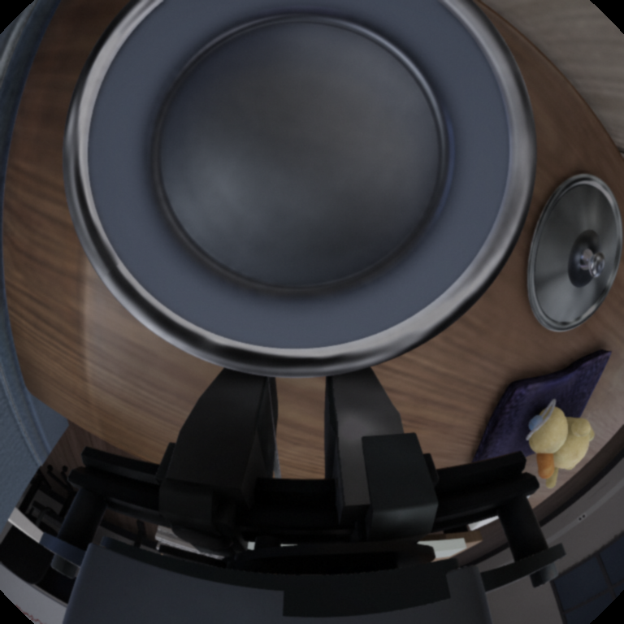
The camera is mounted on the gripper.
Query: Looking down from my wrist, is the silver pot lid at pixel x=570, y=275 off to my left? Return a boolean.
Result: False
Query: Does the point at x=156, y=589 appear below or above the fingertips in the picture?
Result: Below.
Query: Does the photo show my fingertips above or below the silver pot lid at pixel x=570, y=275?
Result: Below.
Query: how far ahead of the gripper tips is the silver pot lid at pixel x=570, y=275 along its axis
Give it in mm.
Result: 37mm.
